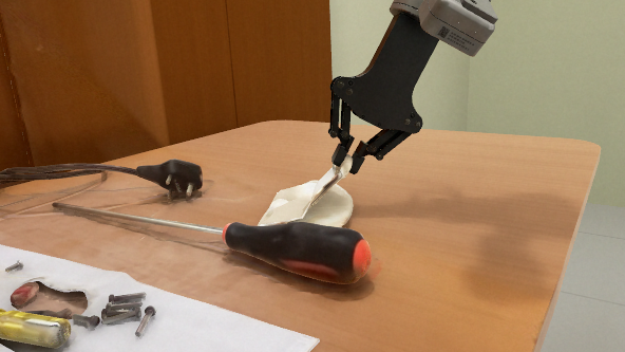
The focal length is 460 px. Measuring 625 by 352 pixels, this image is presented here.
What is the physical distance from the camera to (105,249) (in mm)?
373

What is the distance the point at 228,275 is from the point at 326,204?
0.141 meters

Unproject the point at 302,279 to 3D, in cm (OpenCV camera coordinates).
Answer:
(-0.7, 7.0, 31.0)

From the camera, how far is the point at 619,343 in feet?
4.404

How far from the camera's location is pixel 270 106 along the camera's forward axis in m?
1.058

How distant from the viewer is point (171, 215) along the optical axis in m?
0.443

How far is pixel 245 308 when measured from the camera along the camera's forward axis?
0.920 ft

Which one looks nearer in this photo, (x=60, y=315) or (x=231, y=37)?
(x=60, y=315)

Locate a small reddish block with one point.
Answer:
(30,293)

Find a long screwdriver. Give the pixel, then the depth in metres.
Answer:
[337,255], 0.284 metres

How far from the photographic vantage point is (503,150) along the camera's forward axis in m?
0.621

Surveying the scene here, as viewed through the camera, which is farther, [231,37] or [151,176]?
[231,37]

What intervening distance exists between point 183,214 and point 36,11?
0.396 m

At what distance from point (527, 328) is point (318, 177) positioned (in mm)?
325

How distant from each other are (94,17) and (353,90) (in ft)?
1.589

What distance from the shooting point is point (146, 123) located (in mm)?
783

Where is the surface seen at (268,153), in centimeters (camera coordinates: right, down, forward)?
(-6.4, -3.2, 66.8)

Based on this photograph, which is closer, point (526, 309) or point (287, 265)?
point (526, 309)

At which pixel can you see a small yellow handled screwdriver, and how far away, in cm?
(46, 326), 24.4 cm

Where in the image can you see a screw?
(110, 319)

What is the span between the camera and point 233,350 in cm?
24.0
